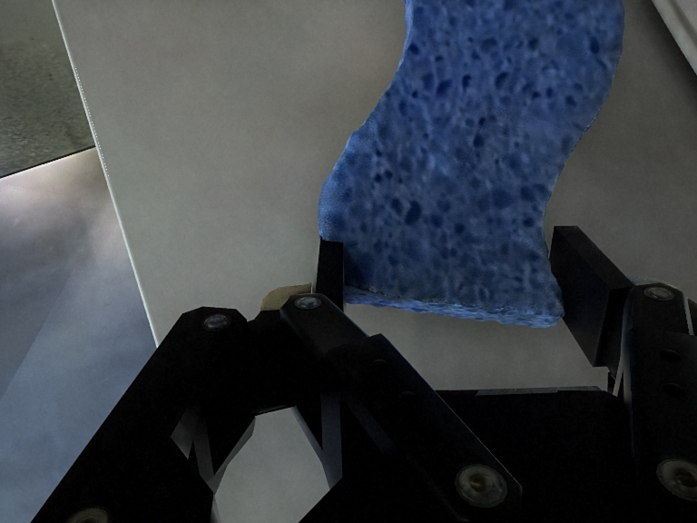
farther target (the point at [23, 518], the blue sponge at [489, 135])	the point at [23, 518]
the point at [489, 340] depth value	20.7 centimetres
the blue sponge at [489, 135] / the point at [56, 422] distance	32.4 centimetres
the point at [529, 97] camera depth	16.6 centimetres
the point at [515, 234]/the point at [56, 422] farther from lens	the point at [56, 422]
the point at [485, 120] distance from viewpoint	16.5 centimetres
